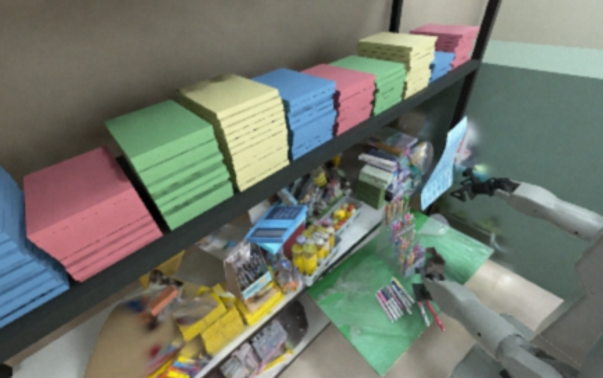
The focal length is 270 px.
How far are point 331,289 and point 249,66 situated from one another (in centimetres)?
108.9

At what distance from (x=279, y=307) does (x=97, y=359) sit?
1.980ft

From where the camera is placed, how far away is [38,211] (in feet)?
1.527

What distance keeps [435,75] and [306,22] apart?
615mm

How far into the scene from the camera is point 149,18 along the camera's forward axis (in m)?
0.815

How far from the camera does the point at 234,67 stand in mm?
1073

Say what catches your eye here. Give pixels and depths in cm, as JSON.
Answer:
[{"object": "grey basket", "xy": [346, 200], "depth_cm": 147.0}, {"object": "blue box", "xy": [274, 229], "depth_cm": 106.4}, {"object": "clear plastic pen display stand", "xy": [385, 246], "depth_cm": 134.7}]

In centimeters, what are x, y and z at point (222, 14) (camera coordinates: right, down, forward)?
(-29.0, -63.6, 95.6)

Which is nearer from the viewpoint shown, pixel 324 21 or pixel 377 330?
pixel 377 330

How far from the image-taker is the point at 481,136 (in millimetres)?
1581

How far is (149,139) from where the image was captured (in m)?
0.536

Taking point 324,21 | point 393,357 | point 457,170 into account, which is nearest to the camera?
point 393,357

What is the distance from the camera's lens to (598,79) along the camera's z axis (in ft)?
3.762

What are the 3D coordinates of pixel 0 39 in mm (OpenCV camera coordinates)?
(-750, -372, 631)

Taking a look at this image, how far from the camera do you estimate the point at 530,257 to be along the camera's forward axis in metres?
1.727

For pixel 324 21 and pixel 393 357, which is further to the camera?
pixel 324 21

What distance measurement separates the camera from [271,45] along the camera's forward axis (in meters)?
1.143

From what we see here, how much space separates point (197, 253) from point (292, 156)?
838 millimetres
